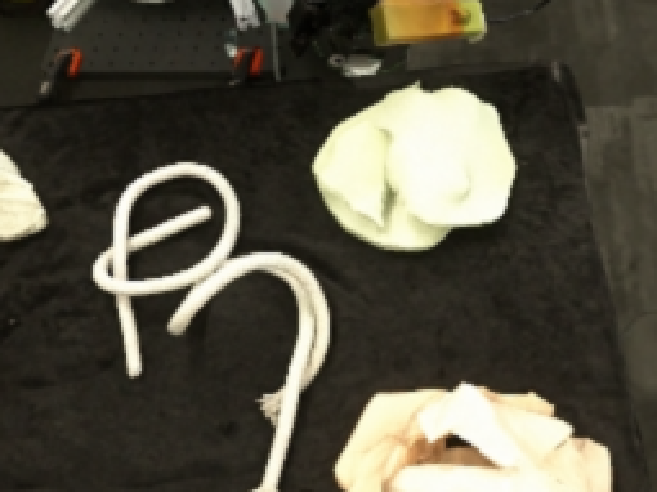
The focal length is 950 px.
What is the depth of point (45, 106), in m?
1.013
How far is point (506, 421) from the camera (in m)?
0.684
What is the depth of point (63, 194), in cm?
94.1
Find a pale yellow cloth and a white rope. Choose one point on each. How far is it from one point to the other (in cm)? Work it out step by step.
Pale yellow cloth: at (428, 155), depth ~ 82.4 cm
White rope: at (230, 233), depth ~ 87.4 cm
Gap in the image plane ~ 19.2 cm
Depth gap = 87.4 - 82.4 = 5.0 cm
Total distance = sqrt(gap in the image plane**2 + depth gap**2) = sqrt(19.2**2 + 5.0**2) = 19.8 cm
